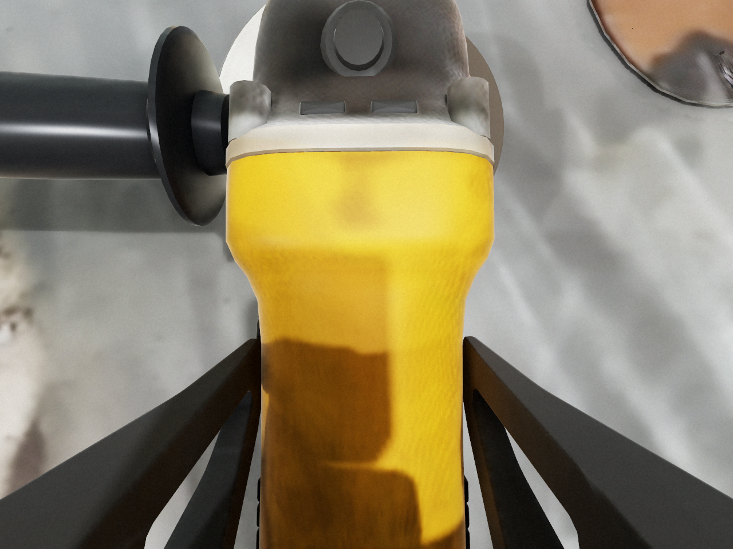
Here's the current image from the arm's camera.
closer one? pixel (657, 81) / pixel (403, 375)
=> pixel (403, 375)
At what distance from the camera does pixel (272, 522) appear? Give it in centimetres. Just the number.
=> 9.1
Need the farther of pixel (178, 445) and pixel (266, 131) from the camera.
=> pixel (266, 131)
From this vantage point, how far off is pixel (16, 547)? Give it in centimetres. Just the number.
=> 4.4
